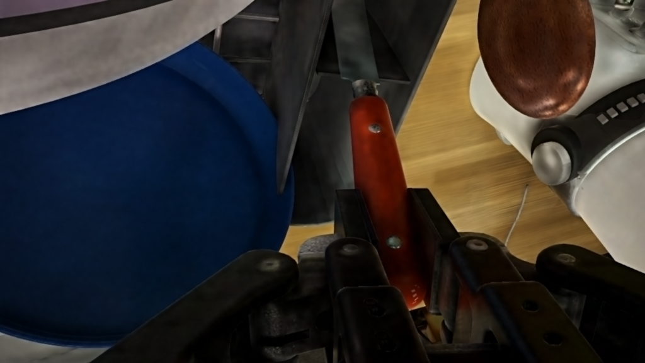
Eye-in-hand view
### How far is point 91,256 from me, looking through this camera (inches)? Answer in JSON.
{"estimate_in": 9.4}

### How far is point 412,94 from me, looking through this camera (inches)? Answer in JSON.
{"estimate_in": 9.9}

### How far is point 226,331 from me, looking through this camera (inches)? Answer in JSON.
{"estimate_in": 3.7}

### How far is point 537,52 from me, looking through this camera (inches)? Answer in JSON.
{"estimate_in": 7.2}

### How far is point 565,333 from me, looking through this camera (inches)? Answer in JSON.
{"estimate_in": 3.3}

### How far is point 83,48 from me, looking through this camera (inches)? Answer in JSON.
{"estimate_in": 3.1}

